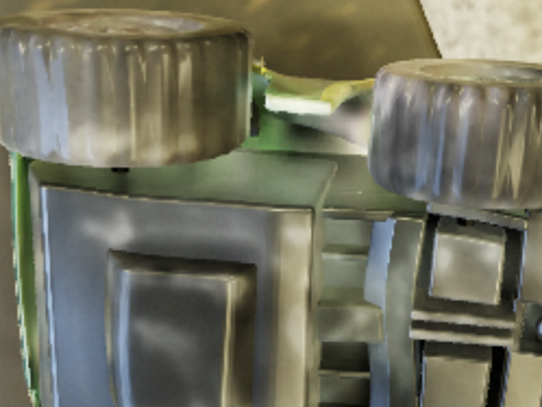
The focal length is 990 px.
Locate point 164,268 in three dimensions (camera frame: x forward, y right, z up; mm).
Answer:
(102, -11, -7)

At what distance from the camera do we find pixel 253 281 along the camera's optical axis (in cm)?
10.4

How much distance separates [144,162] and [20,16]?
0.075 ft

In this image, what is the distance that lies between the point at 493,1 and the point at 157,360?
1.461ft

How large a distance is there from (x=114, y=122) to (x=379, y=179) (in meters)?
0.028

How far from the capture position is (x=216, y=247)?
10.5cm

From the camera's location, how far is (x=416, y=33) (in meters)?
0.141

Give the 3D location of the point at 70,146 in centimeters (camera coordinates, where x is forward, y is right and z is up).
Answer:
(9.7, -1.9, 0.5)

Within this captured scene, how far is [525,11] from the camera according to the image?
1.689ft

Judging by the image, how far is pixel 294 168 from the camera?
11.6cm

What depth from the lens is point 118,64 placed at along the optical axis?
0.308ft

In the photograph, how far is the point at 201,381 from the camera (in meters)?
0.105

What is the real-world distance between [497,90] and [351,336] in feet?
0.117

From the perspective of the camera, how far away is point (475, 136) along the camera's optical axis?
9.4cm

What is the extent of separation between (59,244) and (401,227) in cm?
3.7

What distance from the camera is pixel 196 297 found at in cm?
10.2

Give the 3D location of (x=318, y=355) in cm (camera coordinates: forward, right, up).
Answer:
(11.8, 0.6, -1.8)
